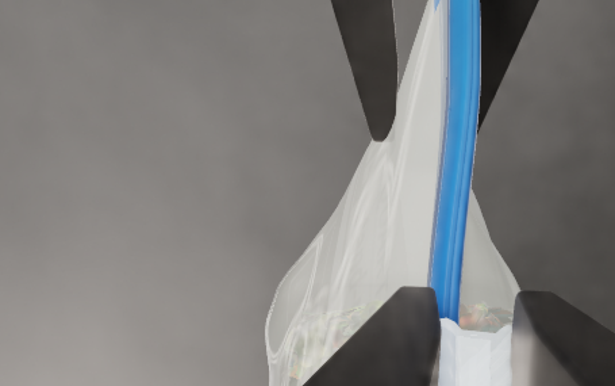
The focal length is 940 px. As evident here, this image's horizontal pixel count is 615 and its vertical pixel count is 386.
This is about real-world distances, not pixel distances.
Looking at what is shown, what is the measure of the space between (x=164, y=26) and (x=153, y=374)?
126 millimetres

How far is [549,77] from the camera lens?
1.027 ft

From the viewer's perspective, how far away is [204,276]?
28.6 centimetres

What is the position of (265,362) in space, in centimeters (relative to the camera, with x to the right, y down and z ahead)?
(-1.2, 4.9, 27.2)

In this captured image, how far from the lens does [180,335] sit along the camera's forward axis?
278 millimetres

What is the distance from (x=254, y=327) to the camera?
0.910 feet

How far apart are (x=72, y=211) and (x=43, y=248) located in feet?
0.047

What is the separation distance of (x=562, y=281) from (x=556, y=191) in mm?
30

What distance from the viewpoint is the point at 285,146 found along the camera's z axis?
12.06 inches

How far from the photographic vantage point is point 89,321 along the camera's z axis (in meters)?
0.282

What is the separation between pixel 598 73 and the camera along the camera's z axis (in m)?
0.313

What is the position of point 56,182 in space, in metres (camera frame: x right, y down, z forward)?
(-0.080, -0.003, 0.305)

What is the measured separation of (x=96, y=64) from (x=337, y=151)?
90 mm

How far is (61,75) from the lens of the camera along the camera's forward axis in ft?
1.068

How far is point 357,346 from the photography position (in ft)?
0.287

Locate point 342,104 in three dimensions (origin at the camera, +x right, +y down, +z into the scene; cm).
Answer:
(1.2, -2.9, 31.3)

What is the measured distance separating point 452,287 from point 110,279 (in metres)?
0.190

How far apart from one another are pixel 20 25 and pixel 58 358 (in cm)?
12.5
